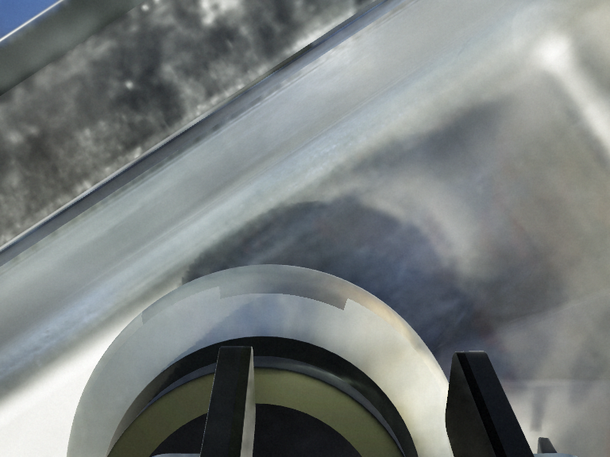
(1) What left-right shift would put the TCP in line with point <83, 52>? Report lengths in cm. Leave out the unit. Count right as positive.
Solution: -8.4
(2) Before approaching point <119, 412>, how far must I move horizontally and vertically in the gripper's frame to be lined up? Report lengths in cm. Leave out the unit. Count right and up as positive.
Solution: [-7.7, -7.0]
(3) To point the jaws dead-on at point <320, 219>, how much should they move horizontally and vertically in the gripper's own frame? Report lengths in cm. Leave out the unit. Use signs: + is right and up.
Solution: [-0.1, -6.0]
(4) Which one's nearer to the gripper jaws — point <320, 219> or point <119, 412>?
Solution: point <119, 412>
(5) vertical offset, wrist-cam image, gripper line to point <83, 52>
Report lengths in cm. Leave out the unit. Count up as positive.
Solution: +5.1
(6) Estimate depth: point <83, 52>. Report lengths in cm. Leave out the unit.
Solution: 20.5
